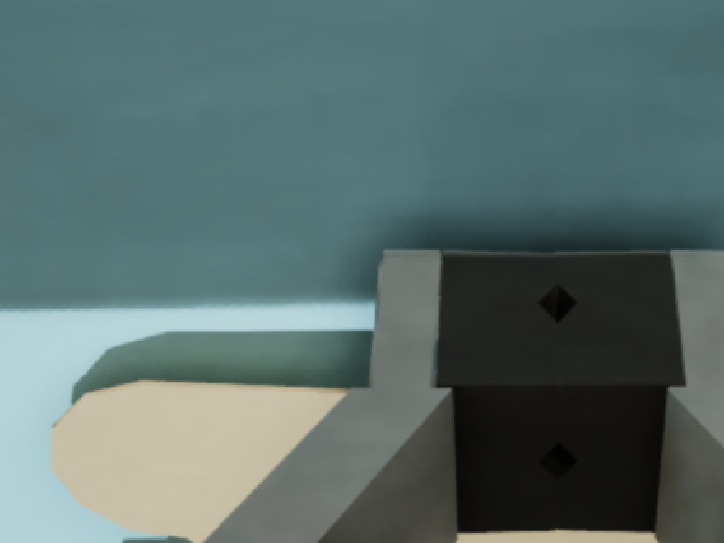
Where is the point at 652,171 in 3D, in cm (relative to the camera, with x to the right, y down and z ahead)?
(2.5, -0.9, 13.8)

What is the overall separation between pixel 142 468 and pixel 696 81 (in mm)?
67

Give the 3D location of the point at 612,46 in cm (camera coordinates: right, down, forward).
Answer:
(2.0, -1.8, 13.0)

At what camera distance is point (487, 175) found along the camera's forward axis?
5.49 inches

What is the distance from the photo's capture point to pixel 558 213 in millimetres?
142

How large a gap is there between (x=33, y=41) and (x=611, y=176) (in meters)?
0.049

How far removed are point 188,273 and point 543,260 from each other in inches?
1.36

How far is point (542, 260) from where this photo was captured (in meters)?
0.132

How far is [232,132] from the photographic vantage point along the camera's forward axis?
13.8 cm

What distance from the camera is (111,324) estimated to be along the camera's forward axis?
6.04 inches

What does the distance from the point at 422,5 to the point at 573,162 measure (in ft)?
0.067

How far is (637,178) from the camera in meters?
0.139

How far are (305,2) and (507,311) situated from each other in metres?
0.029

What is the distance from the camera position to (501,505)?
5.20 inches

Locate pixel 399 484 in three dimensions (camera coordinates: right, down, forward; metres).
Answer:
(0.003, 0.015, 0.120)

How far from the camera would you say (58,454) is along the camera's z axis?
0.160m

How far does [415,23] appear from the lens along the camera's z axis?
12.9cm
